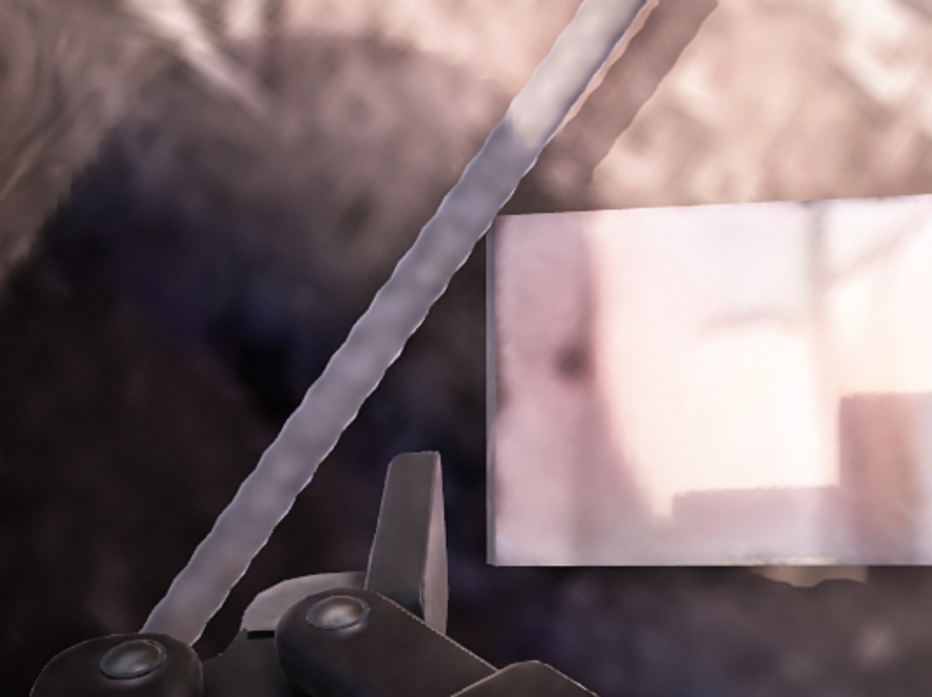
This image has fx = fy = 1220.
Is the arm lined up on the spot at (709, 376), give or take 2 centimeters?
yes
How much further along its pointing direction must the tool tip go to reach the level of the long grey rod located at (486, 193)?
2.5 centimeters
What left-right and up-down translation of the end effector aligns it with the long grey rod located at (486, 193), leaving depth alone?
3.8 centimeters left / 3.3 centimeters up
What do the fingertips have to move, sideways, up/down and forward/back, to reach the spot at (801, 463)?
0.9 centimeters right / 0.4 centimeters down / 0.7 centimeters forward
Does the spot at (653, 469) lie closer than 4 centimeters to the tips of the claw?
yes
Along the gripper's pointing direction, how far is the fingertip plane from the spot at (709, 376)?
1.3 centimeters
